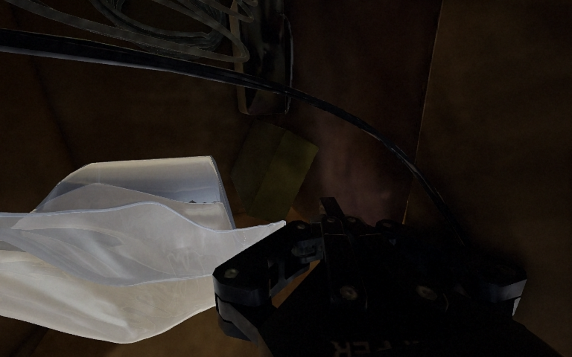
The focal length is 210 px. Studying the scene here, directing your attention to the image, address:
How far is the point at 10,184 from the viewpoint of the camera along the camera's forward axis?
158 mm

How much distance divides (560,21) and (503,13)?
18 mm

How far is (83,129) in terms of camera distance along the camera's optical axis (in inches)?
8.83

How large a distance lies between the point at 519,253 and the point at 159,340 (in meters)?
0.215

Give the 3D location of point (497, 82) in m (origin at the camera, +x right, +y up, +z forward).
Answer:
(0.083, 0.038, 0.083)

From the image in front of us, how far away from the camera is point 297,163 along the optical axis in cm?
19.6

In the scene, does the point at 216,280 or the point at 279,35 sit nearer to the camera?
the point at 216,280

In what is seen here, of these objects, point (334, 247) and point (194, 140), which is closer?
point (334, 247)

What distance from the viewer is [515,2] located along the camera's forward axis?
75 mm

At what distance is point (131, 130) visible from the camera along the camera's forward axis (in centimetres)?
24.0

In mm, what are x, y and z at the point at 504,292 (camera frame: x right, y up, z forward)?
(81, -42, 78)

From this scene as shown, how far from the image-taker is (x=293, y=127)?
253 millimetres

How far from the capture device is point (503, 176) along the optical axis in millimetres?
86

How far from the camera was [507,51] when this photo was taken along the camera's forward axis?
0.079 meters

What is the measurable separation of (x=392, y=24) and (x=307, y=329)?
0.522 feet

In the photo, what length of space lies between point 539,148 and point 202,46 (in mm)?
238

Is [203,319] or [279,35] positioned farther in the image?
[279,35]
